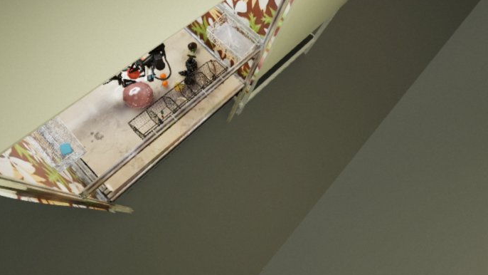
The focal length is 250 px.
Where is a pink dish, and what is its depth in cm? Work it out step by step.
Position in the image: (137, 95)
Edge pixels: (125, 101), (151, 88)
Size in pixels = sqrt((151 - 125)^2 + (101 - 88)^2) = 29 px
True size ≈ 18.7 cm
Distance from the camera = focal length * true size / size in pixels = 250 * 18.7 / 29 = 161.2 cm
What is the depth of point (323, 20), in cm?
205.5
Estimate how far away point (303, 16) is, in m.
1.487
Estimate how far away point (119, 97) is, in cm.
161.6
